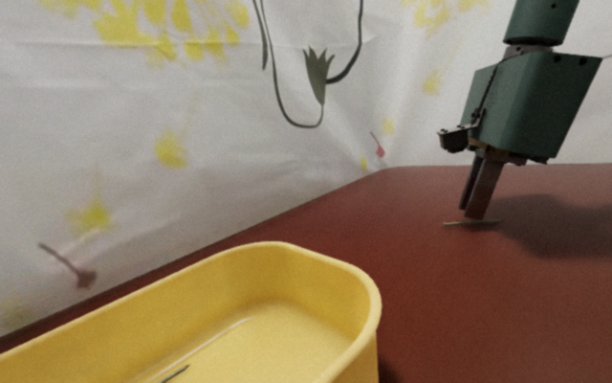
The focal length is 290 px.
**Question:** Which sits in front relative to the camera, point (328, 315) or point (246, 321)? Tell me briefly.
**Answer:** It looks like point (328, 315) is nearer.

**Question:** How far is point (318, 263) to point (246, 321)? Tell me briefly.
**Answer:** Close to 9.5 cm.

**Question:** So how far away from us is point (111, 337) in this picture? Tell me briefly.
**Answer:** Point (111, 337) sits about 19.6 cm away.

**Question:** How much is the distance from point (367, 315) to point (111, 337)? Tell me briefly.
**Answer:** The distance is about 17.4 cm.

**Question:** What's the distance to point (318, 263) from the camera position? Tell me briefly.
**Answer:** Maybe 20.0 cm.

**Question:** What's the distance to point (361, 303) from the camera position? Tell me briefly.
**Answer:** Estimated at 16.7 cm.

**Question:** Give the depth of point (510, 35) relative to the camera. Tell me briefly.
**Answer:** Point (510, 35) sits about 26.4 cm away.

